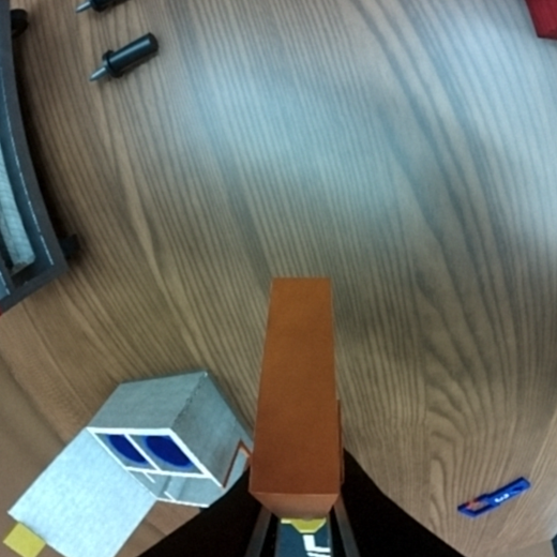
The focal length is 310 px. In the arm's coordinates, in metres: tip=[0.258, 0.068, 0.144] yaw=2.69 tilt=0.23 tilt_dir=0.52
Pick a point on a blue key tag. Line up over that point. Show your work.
Blue key tag: at (497, 496)
Where the gripper would land: (332, 292)
Gap right in the image ≈ 0.203 m
Gap up in the image ≈ -0.237 m
Image right, in the arm's axes = (cos(yaw), sin(yaw)) = (cos(2.69), sin(2.69)) = (-0.900, 0.436)
Image up, in the arm's axes = (-sin(yaw), cos(yaw)) = (-0.436, -0.900)
Move = gap right × image right + gap up × image up = 0.203 × (-0.900, 0.436) + (-0.237) × (-0.436, -0.900) = (-0.079, 0.302) m
Target = tip + move = (0.258, 0.068) + (-0.079, 0.302) = (0.179, 0.370) m
Distance to move = √((-0.079)² + 0.302²) = 0.312 m
Lined up before moving (within 0.02 m)? 0.312 ≥ 0.02, so no
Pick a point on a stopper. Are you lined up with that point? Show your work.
Stopper: at (140, 47)
Where the gripper would land: (332, 292)
Gap right in the image ≈ -0.105 m
Gap up in the image ≈ 0.152 m
Image right, in the arm's axes = (cos(yaw), sin(yaw)) = (cos(2.69), sin(2.69)) = (-0.900, 0.436)
Image up, in the arm's axes = (-sin(yaw), cos(yaw)) = (-0.436, -0.900)
Move = gap right × image right + gap up × image up = -0.105 × (-0.900, 0.436) + 0.152 × (-0.436, -0.900) = (0.028, -0.183) m
Target = tip + move = (0.258, 0.068) + (0.028, -0.183) = (0.286, -0.115) m
Distance to move = √(0.028² + (-0.183)²) = 0.185 m
Lined up (within 0.02 m)? 0.185 ≥ 0.02, so no
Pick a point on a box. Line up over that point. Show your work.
Box: at (87, 524)
Where the gripper would land: (332, 292)
Gap right in the image ≈ -0.188 m
Gap up in the image ≈ -0.167 m
Image right, in the arm's axes = (cos(yaw), sin(yaw)) = (cos(2.69), sin(2.69)) = (-0.900, 0.436)
Image up, in the arm's axes = (-sin(yaw), cos(yaw)) = (-0.436, -0.900)
Move = gap right × image right + gap up × image up = -0.188 × (-0.900, 0.436) + (-0.167) × (-0.436, -0.900) = (0.242, 0.068) m
Target = tip + move = (0.258, 0.068) + (0.242, 0.068) = (0.500, 0.136) m
Distance to move = √(0.242² + 0.068²) = 0.251 m
Lined up before moving (within 0.02 m)? 0.251 ≥ 0.02, so no
